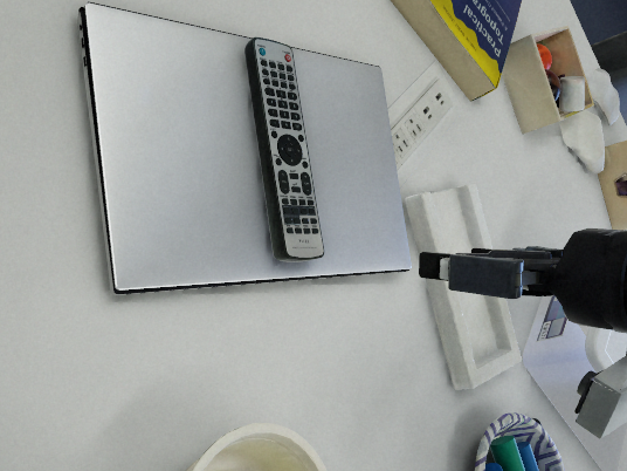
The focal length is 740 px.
the silver laptop at (192, 229) depth value (centimeters): 60.5
the surface at (188, 398) ↔ the silver laptop at (192, 229) distance (centimeters): 13.7
the surface at (469, 256)–the surface at (474, 346) distance (centimeters): 32.9
